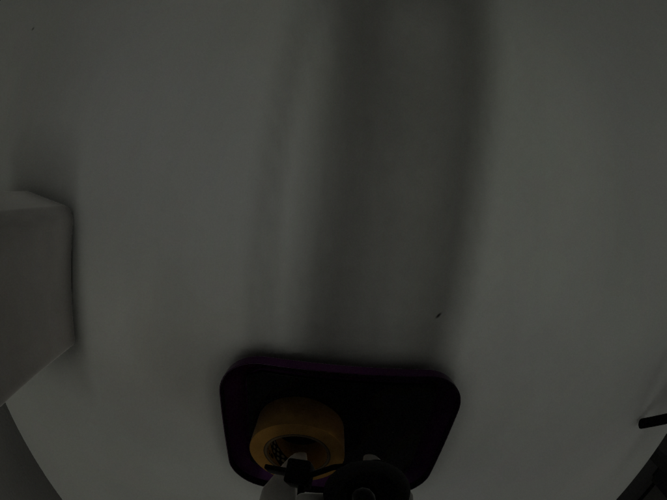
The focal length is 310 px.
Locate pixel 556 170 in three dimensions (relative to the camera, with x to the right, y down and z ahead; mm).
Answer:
(99, -35, 107)

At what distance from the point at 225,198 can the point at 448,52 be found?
10.7 centimetres

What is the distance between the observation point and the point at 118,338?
125mm

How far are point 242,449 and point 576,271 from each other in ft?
0.63

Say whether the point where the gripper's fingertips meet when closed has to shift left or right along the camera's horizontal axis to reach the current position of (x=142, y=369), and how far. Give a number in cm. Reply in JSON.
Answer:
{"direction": "left", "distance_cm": 9.7}

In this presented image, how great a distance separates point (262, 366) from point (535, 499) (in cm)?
26.5

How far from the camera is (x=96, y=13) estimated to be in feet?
0.30

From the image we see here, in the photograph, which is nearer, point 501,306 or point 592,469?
point 501,306

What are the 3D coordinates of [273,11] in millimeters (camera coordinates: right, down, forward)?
(-24, -97, 96)

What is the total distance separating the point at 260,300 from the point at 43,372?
0.19 m

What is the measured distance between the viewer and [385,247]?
11.5 cm

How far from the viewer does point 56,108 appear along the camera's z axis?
10.1 centimetres

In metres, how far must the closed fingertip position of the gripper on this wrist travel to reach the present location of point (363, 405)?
0.03

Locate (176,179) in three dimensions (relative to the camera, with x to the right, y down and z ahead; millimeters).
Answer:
(-64, -29, 110)

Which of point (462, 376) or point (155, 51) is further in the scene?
point (462, 376)

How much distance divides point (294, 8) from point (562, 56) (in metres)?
0.12

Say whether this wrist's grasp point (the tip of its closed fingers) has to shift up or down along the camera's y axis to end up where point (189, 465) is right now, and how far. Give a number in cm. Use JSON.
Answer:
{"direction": "down", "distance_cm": 5.0}

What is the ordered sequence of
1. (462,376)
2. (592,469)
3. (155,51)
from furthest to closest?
(592,469), (462,376), (155,51)

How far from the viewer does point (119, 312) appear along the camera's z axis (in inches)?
4.82

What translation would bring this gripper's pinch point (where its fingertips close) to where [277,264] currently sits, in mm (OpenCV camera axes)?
(-20, -79, 11)

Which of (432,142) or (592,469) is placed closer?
(432,142)

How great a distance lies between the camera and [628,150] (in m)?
0.10

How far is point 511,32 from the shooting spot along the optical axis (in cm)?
9.5

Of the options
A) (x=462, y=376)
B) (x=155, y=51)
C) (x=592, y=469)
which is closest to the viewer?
(x=155, y=51)

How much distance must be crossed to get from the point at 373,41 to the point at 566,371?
19.2 cm

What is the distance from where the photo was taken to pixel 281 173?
0.11 m

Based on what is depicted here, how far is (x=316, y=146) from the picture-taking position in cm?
10.8
